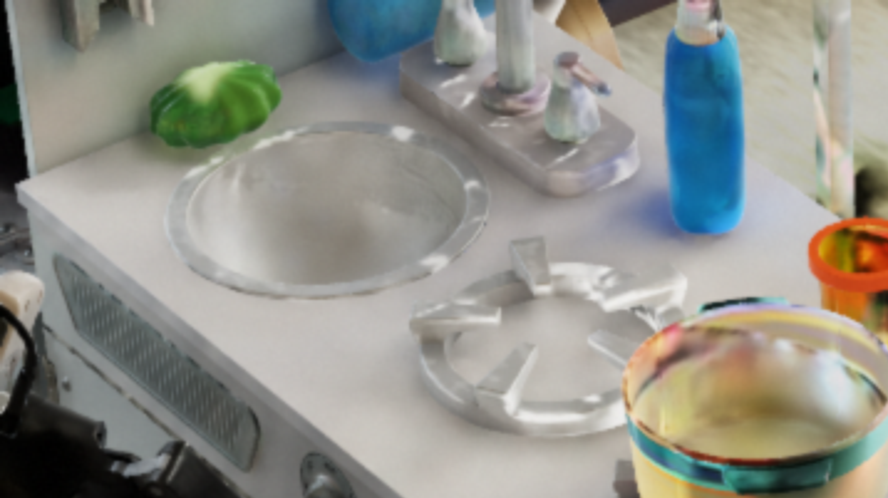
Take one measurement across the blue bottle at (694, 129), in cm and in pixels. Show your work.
Real span ≈ 3.9 cm
Edges: (664, 131), (744, 128)
Apparent span = sqrt((744 - 664)^2 + (131 - 128)^2) = 80 px
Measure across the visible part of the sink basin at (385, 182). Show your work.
Real span ≈ 16.6 cm
Edges: (166, 211), (490, 211)
Apparent span = 490 - 166 = 324 px
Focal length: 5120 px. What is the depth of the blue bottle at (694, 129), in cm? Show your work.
Distance from the camera = focal length * real span / apparent span = 5120 * 3.9 / 80 = 249.6 cm
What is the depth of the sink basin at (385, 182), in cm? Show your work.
Distance from the camera = focal length * real span / apparent span = 5120 * 16.6 / 324 = 262.3 cm
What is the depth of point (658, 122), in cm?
265.7
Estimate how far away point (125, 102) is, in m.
2.66
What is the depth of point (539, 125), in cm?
263.0
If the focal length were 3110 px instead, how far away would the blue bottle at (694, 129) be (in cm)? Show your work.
Distance from the camera = focal length * real span / apparent span = 3110 * 3.9 / 80 = 151.6 cm
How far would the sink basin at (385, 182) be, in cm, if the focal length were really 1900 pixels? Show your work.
Distance from the camera = focal length * real span / apparent span = 1900 * 16.6 / 324 = 97.3 cm
